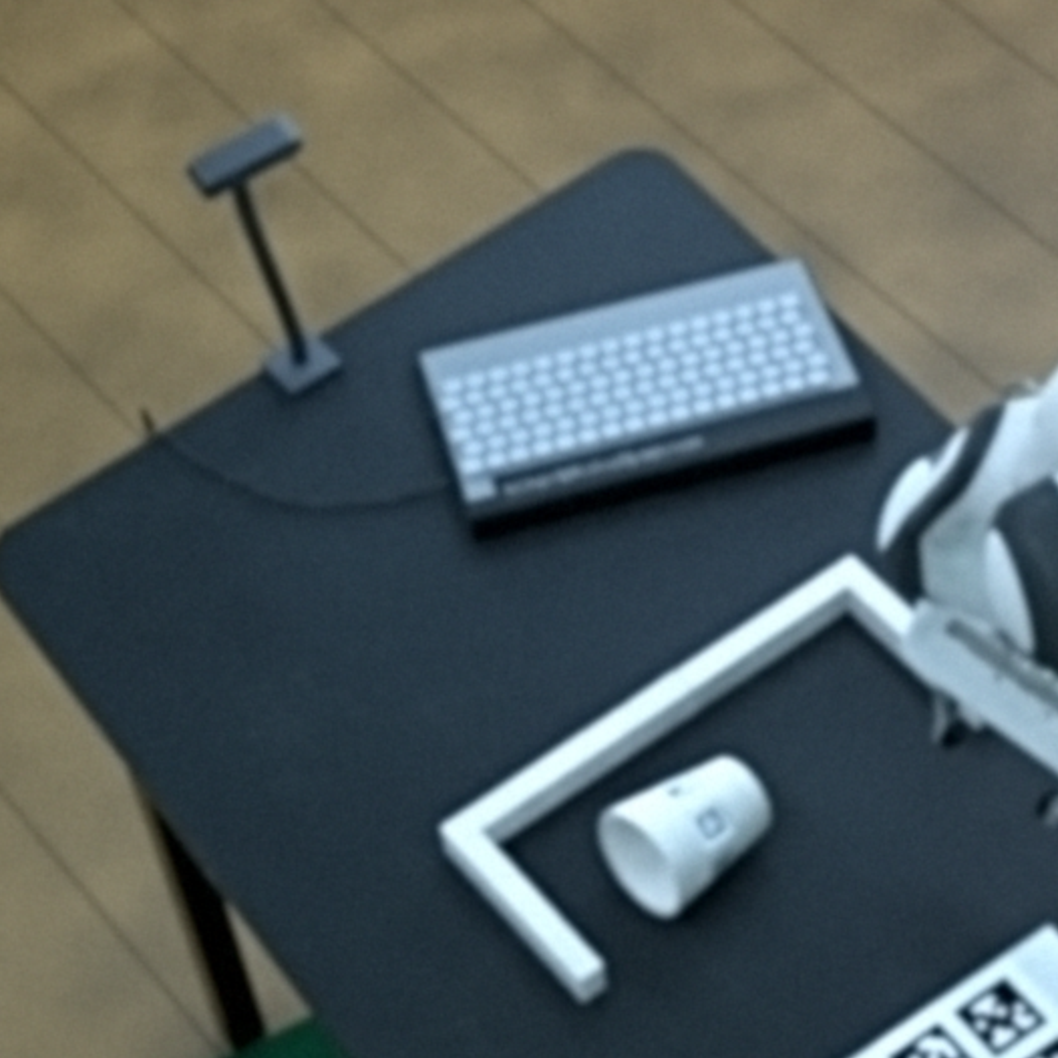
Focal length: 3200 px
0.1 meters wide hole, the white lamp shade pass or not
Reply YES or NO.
YES
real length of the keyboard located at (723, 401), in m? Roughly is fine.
0.3 meters
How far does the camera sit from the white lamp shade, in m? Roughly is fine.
2.3 meters
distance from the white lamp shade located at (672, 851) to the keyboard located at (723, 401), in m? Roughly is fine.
0.5 meters
